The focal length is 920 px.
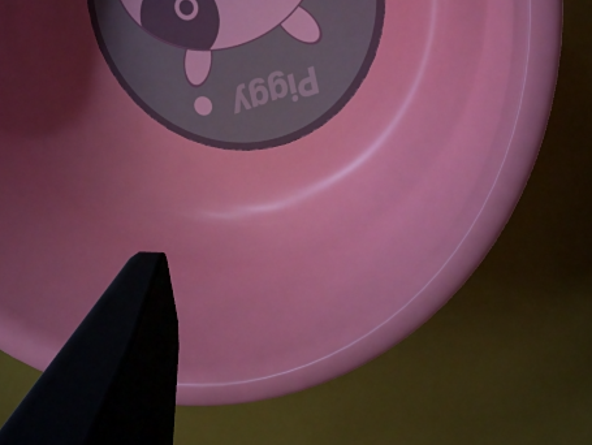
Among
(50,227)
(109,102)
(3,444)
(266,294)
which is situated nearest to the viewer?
(3,444)

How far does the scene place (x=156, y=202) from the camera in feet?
1.62

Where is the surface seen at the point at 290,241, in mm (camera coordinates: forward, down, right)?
(467, 10, -3)

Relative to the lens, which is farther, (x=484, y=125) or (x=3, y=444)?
(x=484, y=125)

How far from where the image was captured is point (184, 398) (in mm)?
393

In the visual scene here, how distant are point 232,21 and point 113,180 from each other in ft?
0.36

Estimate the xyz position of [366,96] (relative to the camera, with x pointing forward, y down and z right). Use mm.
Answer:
(451, -62, 35)

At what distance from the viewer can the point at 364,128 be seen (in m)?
0.46

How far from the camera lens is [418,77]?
43.9 cm

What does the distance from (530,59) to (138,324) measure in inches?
10.00

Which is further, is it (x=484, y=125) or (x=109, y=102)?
(x=109, y=102)

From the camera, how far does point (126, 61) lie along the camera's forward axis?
0.48m

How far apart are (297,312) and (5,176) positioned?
0.555 ft

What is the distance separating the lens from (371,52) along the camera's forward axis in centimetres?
44.3

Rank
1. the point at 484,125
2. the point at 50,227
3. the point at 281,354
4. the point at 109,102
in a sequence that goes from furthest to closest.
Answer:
the point at 109,102 > the point at 50,227 > the point at 281,354 > the point at 484,125

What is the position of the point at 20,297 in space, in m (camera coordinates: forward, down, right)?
(0.423, 0.034, -0.125)

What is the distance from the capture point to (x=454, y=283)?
342 mm

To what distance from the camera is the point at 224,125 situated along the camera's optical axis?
477 mm

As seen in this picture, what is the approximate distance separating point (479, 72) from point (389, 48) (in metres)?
0.06

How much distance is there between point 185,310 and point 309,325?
0.07 m

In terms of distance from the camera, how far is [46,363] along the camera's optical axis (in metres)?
0.41

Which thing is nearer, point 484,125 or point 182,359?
point 484,125

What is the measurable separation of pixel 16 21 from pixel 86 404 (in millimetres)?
450
